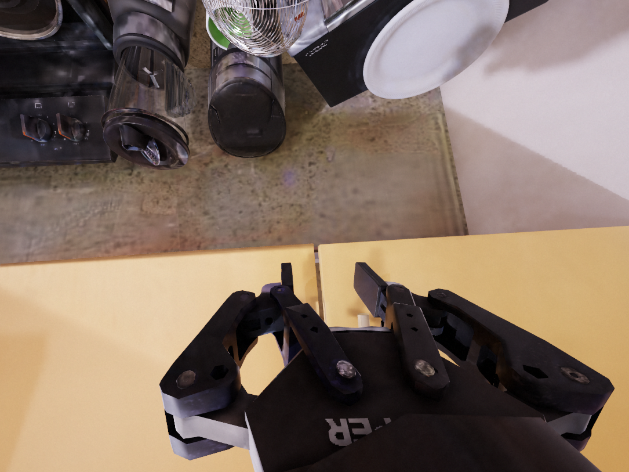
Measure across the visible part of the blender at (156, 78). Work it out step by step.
True size ≈ 14.1 cm
Edge pixels: (116, 73), (191, 83)
Size in pixels = √((191 - 116)² + (83 - 73)²) = 76 px
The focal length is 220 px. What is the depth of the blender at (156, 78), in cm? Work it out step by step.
Depth = focal length · true size / size in pixels = 220 · 14.1 / 76 = 40.8 cm
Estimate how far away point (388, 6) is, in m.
0.354
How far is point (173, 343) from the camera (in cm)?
26.8
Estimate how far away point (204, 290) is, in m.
0.278
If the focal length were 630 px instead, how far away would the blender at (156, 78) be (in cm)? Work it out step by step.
Depth = focal length · true size / size in pixels = 630 · 14.1 / 76 = 116.9 cm
